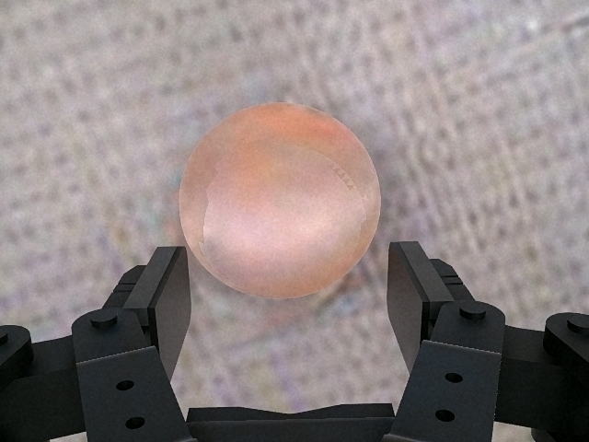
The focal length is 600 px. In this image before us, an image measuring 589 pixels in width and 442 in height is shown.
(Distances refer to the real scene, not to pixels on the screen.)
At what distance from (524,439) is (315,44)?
188mm

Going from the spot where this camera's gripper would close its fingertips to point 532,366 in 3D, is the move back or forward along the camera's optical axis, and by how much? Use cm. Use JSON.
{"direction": "back", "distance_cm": 4.9}

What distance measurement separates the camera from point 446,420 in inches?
3.11

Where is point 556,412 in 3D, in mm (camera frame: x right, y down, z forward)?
(48, 35, 108)

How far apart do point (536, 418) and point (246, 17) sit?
163 mm

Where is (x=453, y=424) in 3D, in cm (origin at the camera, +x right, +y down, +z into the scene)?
(2.0, 2.6, 7.6)

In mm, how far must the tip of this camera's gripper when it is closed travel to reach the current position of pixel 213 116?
91

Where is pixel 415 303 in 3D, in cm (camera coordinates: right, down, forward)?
(2.6, 1.8, 12.7)

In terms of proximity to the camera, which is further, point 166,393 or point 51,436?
point 51,436

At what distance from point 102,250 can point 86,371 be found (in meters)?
0.153

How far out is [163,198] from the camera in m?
0.230

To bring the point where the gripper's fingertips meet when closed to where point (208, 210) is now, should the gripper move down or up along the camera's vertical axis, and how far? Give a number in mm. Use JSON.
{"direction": "up", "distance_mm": 19}

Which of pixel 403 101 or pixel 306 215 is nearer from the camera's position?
pixel 306 215

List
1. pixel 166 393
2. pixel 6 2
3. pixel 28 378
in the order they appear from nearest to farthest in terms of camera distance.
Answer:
pixel 166 393
pixel 28 378
pixel 6 2

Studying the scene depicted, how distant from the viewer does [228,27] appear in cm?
21.5

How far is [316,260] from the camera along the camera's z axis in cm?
16.7

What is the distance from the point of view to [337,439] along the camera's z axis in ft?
0.270

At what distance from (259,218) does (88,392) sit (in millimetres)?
83

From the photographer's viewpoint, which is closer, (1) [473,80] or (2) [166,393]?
(2) [166,393]

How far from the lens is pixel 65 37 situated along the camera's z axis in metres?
0.215

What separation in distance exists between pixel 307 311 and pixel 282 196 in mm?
93

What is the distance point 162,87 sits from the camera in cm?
22.0

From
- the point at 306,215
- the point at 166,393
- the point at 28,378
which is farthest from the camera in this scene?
the point at 306,215

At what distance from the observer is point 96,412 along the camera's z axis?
0.259ft

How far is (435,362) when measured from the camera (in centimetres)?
8.9

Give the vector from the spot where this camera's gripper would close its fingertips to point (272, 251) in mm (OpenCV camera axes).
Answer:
(-4, -8, 4)

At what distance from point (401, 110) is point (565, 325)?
13.0cm
